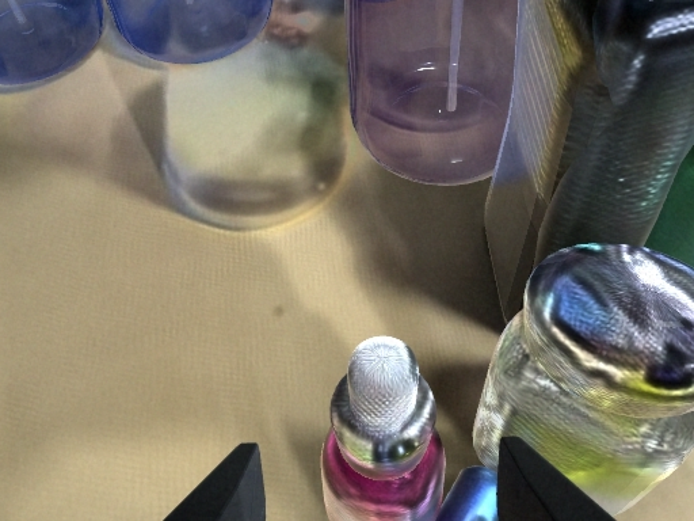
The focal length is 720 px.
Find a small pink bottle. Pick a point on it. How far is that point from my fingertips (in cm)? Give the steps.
Where the fingertips would meet: pixel (379, 470), depth ≈ 11.4 cm
Small pink bottle: pixel (386, 433), depth ≈ 14.6 cm
Forward = object depth − fingertip depth = 14.6 − 11.4 = 3.2 cm
Right of the fingertips ≈ 0.3 cm
Down from the fingertips ≈ 0.2 cm
Total distance = √(forward² + right² + down²) = √(3.2² + 0.3² + 0.2²) = 3.2 cm
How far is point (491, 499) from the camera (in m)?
0.192
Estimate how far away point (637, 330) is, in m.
0.135
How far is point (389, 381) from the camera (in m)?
0.131
